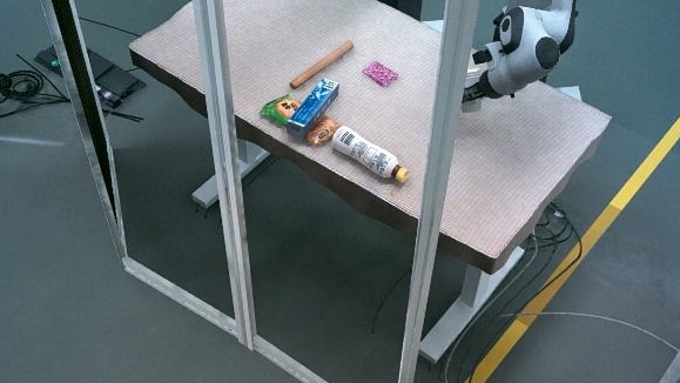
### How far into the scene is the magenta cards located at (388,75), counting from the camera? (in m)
Approx. 2.45 m

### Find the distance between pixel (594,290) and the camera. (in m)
Approx. 2.81 m

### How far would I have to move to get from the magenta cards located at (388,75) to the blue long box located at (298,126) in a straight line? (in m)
Approx. 0.35 m

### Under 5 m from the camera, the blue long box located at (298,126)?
Yes

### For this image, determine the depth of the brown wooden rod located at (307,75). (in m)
Approx. 2.42 m

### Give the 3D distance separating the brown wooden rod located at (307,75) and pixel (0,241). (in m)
Approx. 1.23 m

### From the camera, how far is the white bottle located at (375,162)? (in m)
Approx. 2.18 m

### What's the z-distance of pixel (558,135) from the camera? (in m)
Approx. 2.32 m

